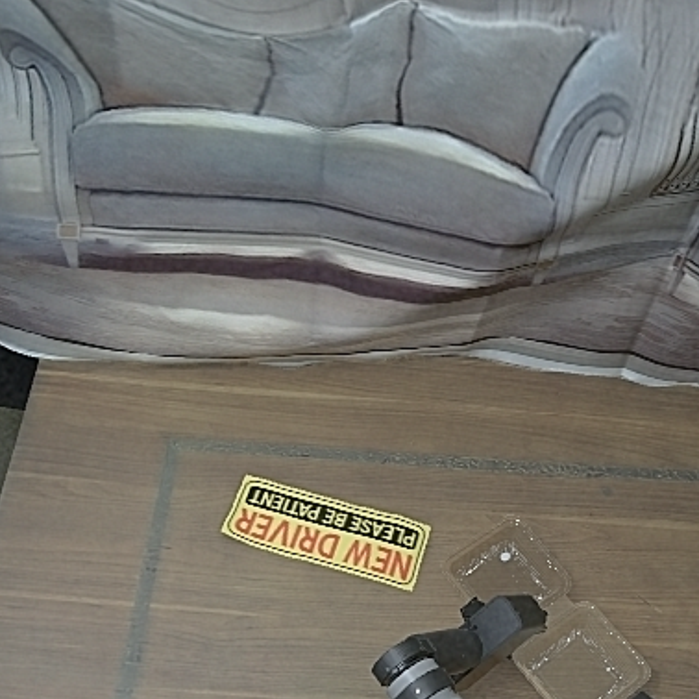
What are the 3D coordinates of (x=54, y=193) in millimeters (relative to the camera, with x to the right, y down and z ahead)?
(-358, -189, 1367)

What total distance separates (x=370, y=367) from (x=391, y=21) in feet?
1.871

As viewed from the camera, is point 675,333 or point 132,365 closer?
point 675,333

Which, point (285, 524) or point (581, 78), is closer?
point (581, 78)

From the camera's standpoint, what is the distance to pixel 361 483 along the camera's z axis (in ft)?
4.999

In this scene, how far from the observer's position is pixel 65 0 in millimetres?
1207

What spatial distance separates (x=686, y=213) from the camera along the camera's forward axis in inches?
53.34

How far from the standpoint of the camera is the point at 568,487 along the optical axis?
1.530 meters

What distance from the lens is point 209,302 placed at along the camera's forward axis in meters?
1.486

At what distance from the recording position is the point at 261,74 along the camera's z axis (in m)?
1.256

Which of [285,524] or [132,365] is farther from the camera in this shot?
[132,365]

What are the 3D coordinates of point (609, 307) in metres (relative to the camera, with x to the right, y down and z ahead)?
(0.364, -0.058, 1.528)

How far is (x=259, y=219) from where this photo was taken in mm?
1409

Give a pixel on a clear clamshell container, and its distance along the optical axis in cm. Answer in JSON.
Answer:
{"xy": [583, 675], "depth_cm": 136.3}

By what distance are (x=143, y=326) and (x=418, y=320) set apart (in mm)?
380

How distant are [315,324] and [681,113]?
552mm

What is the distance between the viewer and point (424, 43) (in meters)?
1.235

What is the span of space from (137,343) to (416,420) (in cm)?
41.2
